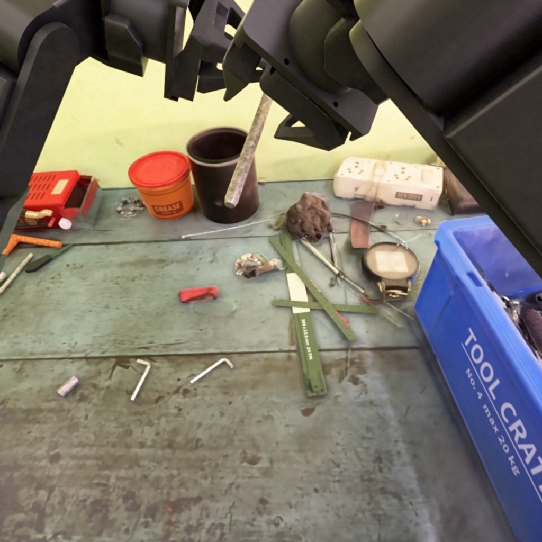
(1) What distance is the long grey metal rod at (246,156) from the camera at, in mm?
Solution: ~295 mm
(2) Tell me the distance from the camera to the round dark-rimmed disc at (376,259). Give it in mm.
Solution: ~620 mm
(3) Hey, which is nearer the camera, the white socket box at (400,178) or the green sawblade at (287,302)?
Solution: The green sawblade
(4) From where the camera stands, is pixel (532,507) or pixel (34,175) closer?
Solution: Pixel (532,507)
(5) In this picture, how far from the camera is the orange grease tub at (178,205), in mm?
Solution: ~734 mm
